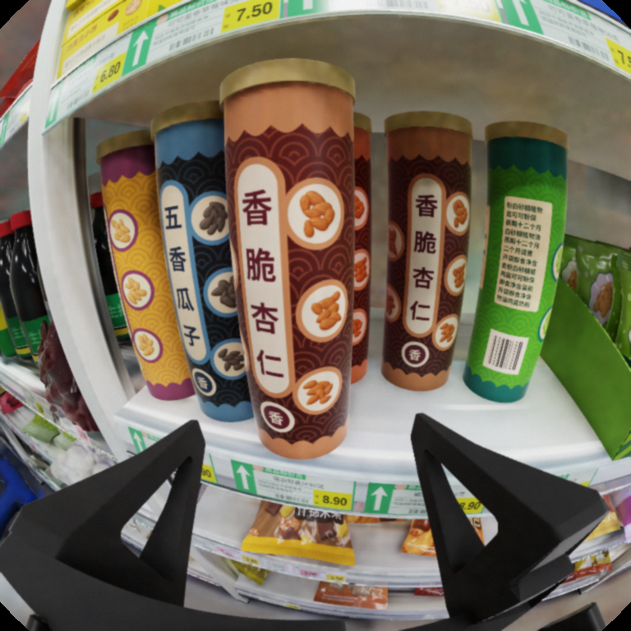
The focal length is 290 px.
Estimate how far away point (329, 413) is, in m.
0.167
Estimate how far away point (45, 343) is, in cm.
18.2
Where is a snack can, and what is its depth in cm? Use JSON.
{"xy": [292, 277], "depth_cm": 13.0}
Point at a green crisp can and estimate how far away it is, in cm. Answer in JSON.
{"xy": [527, 288], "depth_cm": 17.3}
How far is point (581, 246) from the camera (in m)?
0.195
